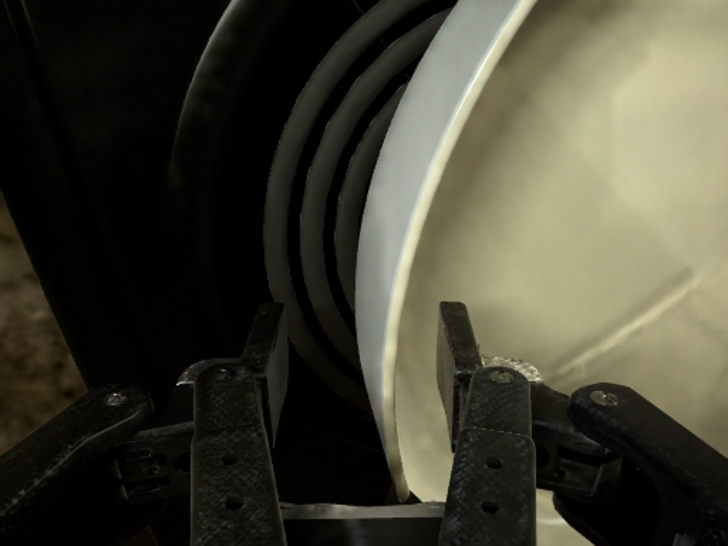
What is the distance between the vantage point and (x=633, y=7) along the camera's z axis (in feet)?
0.596

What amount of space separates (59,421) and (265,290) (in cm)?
11.3

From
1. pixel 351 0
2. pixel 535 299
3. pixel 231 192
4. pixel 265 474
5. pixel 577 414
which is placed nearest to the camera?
pixel 265 474

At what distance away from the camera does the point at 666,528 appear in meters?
0.093

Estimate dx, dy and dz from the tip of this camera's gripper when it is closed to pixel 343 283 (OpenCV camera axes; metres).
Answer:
(-0.006, -0.013, 0.032)

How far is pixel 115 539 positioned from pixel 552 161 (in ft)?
0.541

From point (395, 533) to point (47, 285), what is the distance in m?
0.132

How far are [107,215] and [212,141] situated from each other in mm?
38

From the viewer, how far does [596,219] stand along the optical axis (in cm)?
20.9

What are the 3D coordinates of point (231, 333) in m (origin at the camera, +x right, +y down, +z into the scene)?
(-0.045, 0.020, 0.194)

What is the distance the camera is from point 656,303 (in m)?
0.235

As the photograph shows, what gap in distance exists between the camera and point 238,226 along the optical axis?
196mm

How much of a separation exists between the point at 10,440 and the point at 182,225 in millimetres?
150

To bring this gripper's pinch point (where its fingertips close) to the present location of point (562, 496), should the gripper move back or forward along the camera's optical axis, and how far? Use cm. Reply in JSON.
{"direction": "back", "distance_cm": 4.6}

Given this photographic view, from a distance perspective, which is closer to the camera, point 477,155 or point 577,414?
point 577,414

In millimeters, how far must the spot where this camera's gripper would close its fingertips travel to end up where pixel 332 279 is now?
67

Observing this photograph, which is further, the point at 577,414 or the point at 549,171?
the point at 549,171

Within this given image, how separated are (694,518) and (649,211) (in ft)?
0.500

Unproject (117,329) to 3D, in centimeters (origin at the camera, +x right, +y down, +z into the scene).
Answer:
(-7.6, 1.7, 17.7)

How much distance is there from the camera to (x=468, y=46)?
12.5cm

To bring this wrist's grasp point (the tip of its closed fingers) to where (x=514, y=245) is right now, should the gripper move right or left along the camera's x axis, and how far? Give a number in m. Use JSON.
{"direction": "right", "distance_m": 0.053}

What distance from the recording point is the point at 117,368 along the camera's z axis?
0.596 ft

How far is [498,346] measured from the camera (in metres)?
0.218

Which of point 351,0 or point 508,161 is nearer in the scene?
point 351,0

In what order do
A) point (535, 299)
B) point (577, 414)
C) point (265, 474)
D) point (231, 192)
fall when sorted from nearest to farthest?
point (265, 474)
point (577, 414)
point (231, 192)
point (535, 299)

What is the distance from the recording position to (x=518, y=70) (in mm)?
178

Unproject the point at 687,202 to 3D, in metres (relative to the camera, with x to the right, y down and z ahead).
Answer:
(0.123, -0.027, 0.219)
